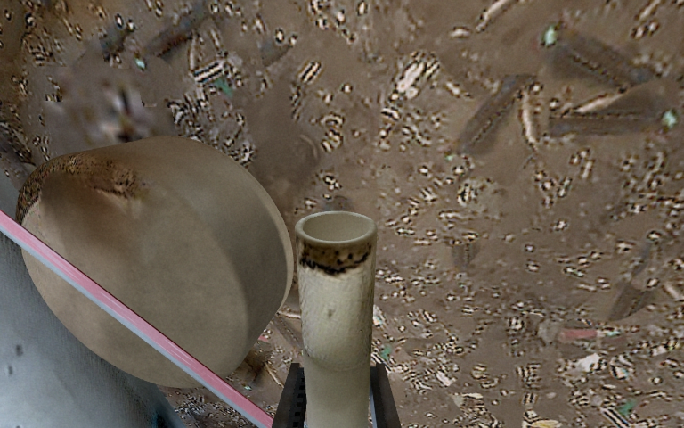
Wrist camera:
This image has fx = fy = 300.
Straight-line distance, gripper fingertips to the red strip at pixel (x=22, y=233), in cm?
21.5cm
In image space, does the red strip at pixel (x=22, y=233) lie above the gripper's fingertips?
yes
